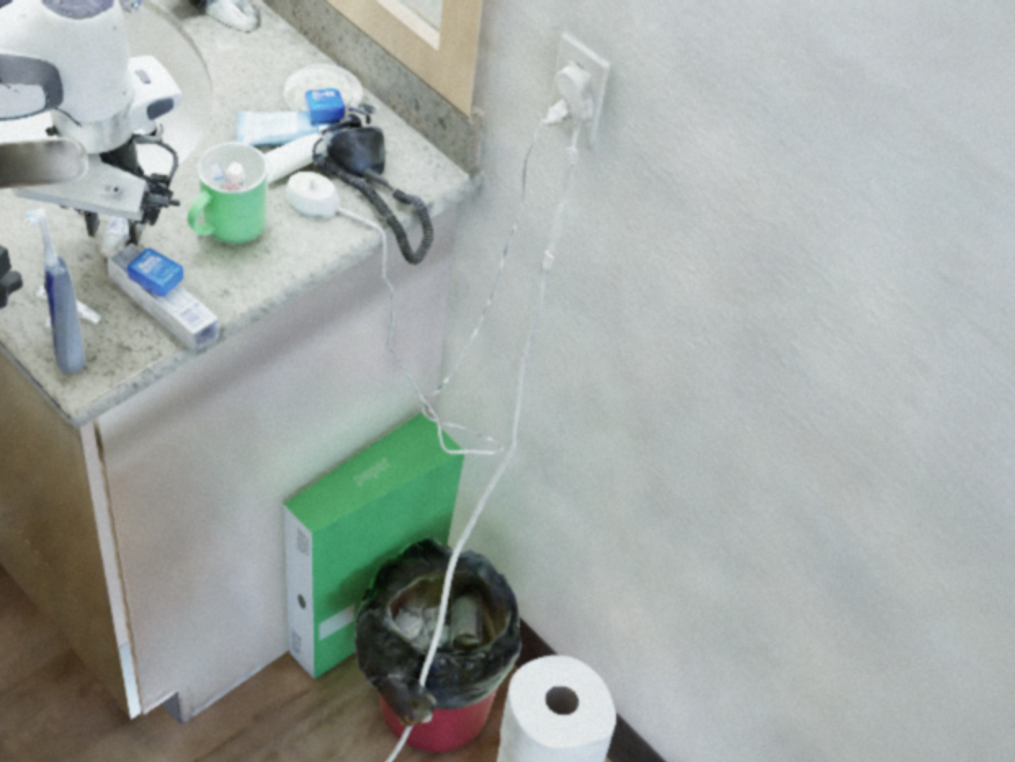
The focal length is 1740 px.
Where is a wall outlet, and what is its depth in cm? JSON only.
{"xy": [599, 71], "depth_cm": 173.0}
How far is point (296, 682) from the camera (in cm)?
259.4
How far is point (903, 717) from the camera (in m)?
1.911
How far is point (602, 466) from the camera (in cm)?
214.0
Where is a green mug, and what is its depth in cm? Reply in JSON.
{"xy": [241, 208], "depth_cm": 188.1}
